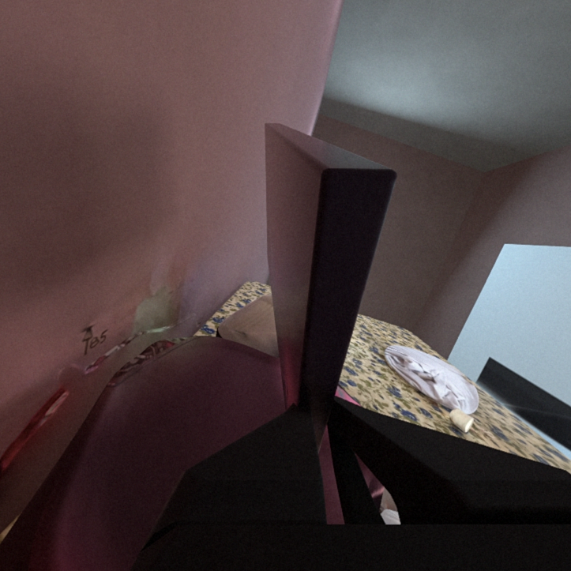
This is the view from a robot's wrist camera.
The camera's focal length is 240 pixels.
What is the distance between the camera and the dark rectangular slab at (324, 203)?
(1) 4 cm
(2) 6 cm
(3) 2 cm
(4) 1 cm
(1)
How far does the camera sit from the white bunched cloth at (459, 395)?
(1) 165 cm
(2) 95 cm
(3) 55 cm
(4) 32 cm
(3)
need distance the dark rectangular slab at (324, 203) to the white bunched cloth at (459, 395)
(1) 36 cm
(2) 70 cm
(2)
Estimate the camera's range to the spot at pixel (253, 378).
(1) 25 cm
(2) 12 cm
(1)
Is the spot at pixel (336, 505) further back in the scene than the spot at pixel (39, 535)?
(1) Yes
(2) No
(1)
